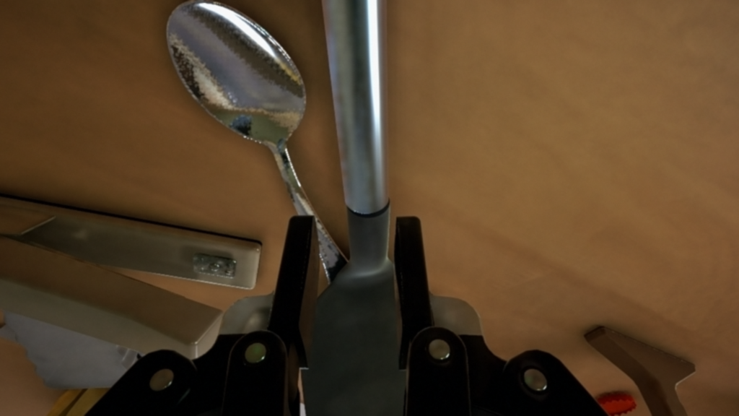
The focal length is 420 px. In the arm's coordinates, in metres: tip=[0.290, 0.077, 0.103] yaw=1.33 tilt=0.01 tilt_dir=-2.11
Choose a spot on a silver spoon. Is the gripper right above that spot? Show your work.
Silver spoon: pixel (239, 67)
Spot straight below the gripper: (358, 169)
Error right in the image ≈ -0.043 m
Error up in the image ≈ 0.029 m
Image right, in the arm's axes = (cos(yaw), sin(yaw)) = (cos(1.33), sin(1.33)) = (0.238, 0.971)
Image up, in the arm's axes = (-sin(yaw), cos(yaw)) = (-0.971, 0.238)
Move = error right * image right + error up * image up = -0.043 * (0.238, 0.971) + 0.029 * (-0.971, 0.238) = (-0.038, -0.035) m
New position = tip + move = (0.290, 0.077) + (-0.038, -0.035) = (0.252, 0.042) m
Length of the move = sqrt((-0.038)^2 + (-0.035)^2) = 0.052 m
Lined up (within 0.02 m)? 0.052 >= 0.02, so no
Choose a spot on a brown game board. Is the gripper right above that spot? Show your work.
Brown game board: pixel (657, 390)
Spot straight below the gripper: (358, 169)
Error right in the image ≈ 0.185 m
Error up in the image ≈ -0.172 m
Image right, in the arm's axes = (cos(yaw), sin(yaw)) = (cos(1.33), sin(1.33)) = (0.238, 0.971)
Image up, in the arm's axes = (-sin(yaw), cos(yaw)) = (-0.971, 0.238)
Move = error right * image right + error up * image up = 0.185 * (0.238, 0.971) + (-0.172) * (-0.971, 0.238) = (0.211, 0.139) m
New position = tip + move = (0.290, 0.077) + (0.211, 0.139) = (0.501, 0.216) m
Length of the move = sqrt(0.211^2 + 0.139^2) = 0.253 m
Lined up (within 0.02 m)? 0.253 >= 0.02, so no
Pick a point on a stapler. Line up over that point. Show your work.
Stapler: pixel (84, 294)
Spot straight below the gripper: (358, 169)
Error right in the image ≈ -0.117 m
Error up in the image ≈ -0.055 m
Image right, in the arm's axes = (cos(yaw), sin(yaw)) = (cos(1.33), sin(1.33)) = (0.238, 0.971)
Image up, in the arm's axes = (-sin(yaw), cos(yaw)) = (-0.971, 0.238)
Move = error right * image right + error up * image up = -0.117 * (0.238, 0.971) + (-0.055) * (-0.971, 0.238) = (0.026, -0.127) m
New position = tip + move = (0.290, 0.077) + (0.026, -0.127) = (0.316, -0.050) m
Length of the move = sqrt(0.026^2 + (-0.127)^2) = 0.130 m
Already lined up (within 0.02 m)? 0.130 >= 0.02, so no
